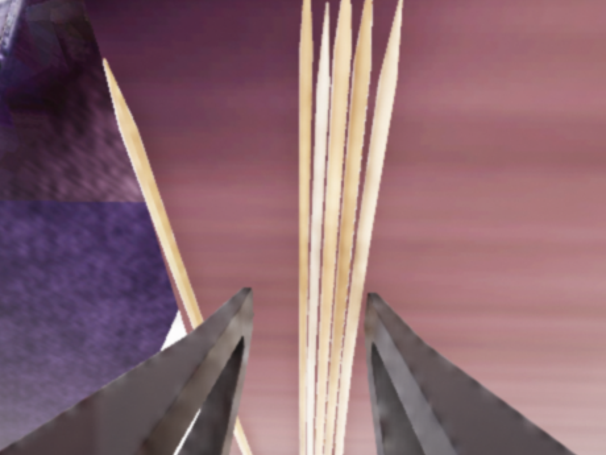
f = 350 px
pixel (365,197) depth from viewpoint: 9 cm
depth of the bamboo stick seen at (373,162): 8 cm
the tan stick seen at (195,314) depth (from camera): 12 cm
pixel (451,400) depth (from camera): 6 cm
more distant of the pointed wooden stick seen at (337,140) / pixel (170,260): Pixel (170,260)
